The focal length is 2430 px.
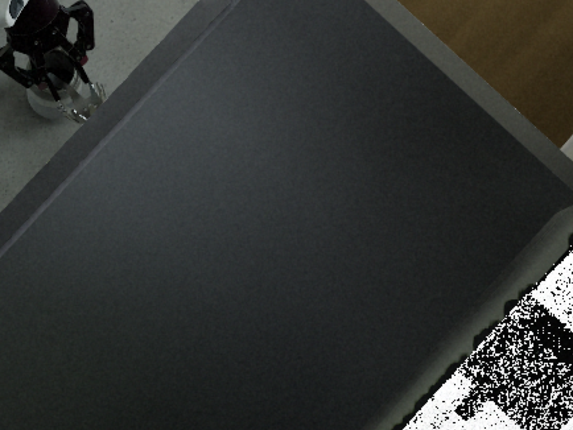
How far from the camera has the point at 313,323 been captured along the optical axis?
73.73 inches

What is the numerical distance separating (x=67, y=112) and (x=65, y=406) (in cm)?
120.1

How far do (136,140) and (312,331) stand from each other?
0.656ft

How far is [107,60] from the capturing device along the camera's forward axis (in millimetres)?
3298

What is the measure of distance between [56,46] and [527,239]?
1.234 metres

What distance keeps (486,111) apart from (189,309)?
27.9cm

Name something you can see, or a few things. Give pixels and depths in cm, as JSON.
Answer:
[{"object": "pasta server utensil", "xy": [78, 104], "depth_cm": 303.3}]

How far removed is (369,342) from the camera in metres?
1.875

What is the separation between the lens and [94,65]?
3.296 metres

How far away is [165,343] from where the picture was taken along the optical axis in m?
1.861

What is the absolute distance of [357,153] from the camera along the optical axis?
1889 millimetres

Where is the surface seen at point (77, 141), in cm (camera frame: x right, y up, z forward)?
(-16.1, 5.6, 186.9)

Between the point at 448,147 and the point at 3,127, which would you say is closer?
the point at 448,147

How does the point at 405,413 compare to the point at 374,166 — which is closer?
the point at 405,413

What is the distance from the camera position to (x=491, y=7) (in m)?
2.448

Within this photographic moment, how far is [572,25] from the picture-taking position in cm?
245.2

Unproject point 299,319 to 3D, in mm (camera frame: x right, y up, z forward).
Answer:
(10, -81, 1872)

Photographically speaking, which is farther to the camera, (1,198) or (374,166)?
(1,198)
